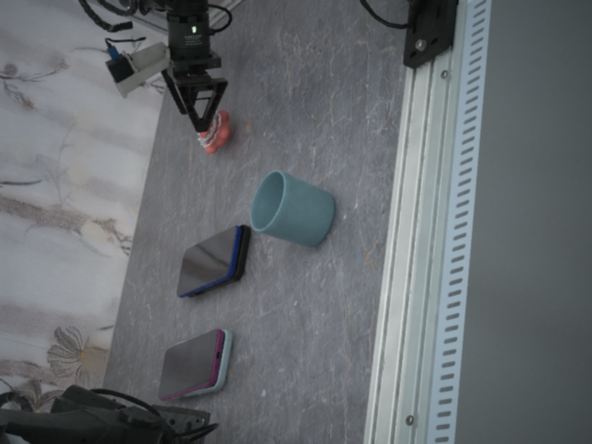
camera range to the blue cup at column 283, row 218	1.14 meters
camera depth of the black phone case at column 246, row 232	1.34 meters
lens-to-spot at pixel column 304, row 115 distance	1.32 meters
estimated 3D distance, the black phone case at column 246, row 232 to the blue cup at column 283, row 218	0.20 meters
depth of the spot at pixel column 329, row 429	1.05 meters
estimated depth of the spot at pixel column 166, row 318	1.49 meters
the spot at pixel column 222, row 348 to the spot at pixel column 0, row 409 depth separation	0.42 meters
